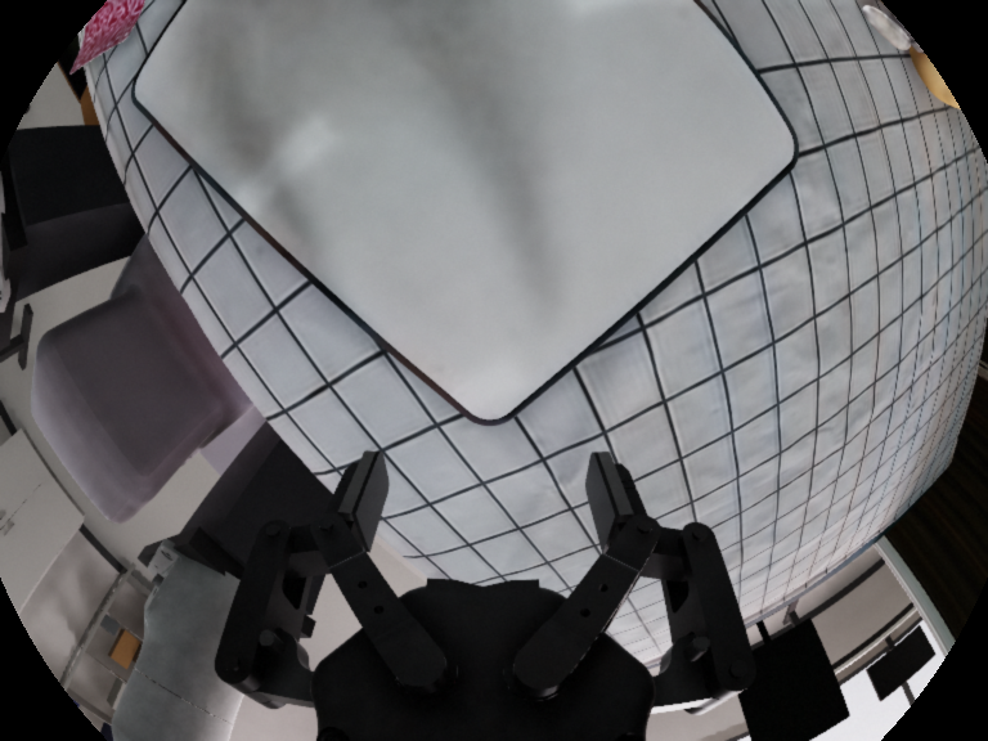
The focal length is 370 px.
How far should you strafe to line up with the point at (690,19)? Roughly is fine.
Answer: right 0.09 m
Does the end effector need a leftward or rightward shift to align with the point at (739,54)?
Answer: right
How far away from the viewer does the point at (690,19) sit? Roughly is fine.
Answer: approx. 0.09 m
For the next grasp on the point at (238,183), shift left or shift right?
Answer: left
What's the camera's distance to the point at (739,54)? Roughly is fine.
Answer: approx. 0.10 m
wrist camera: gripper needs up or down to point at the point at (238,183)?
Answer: up
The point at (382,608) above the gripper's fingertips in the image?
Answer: no
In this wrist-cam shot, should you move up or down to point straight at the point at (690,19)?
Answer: up
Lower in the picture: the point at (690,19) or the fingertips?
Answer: the fingertips
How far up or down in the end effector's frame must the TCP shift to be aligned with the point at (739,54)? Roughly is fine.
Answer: up 0.19 m
